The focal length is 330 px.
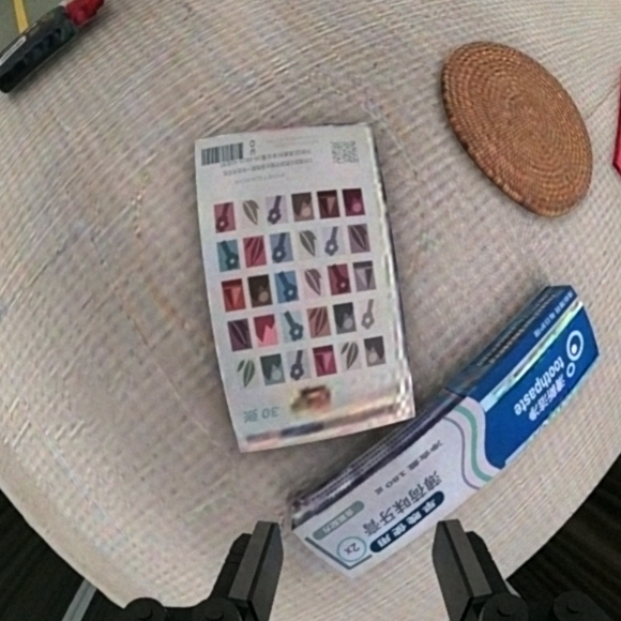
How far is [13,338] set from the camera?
16.3 centimetres

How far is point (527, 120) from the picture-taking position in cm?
17.8

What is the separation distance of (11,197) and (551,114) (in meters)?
0.42

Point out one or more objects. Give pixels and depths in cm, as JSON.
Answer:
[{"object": "brown round woven coaster", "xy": [535, 136], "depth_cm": 17.9}, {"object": "white box", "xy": [275, 256], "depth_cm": 15.9}]

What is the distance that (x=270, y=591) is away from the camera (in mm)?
76

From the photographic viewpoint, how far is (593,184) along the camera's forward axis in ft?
0.63

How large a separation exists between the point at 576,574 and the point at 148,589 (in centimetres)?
88.2

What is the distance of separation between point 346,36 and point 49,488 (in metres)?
0.39

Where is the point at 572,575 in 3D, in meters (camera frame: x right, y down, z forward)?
(0.598, 0.640, 0.407)

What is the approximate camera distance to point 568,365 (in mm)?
159

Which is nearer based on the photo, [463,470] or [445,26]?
[463,470]

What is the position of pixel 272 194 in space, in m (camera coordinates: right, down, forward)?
(-0.020, -0.058, 0.158)

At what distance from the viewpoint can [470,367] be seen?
0.18 m

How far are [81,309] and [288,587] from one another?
0.24 meters

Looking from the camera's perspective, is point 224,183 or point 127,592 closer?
point 224,183

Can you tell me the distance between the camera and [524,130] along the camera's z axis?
17.8cm

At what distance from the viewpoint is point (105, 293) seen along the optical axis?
0.554ft
